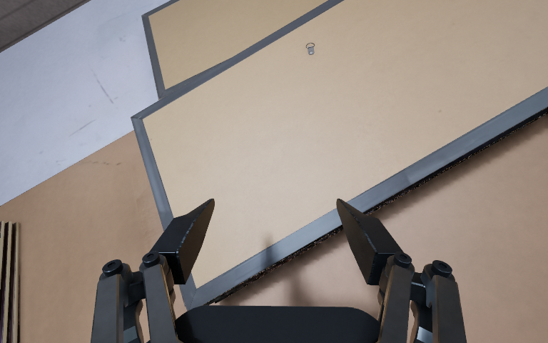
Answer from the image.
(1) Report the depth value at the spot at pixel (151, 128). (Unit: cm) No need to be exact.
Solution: Roughly 33 centimetres.
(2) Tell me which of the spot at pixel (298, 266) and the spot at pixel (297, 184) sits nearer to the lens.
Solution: The spot at pixel (297, 184).
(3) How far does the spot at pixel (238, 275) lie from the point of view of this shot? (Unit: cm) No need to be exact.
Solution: Roughly 24 centimetres.
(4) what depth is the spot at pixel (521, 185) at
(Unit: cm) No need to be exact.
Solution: Roughly 30 centimetres.
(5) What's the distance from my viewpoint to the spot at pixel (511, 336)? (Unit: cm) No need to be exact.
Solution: Roughly 25 centimetres.
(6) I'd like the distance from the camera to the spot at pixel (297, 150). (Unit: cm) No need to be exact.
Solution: Roughly 27 centimetres.
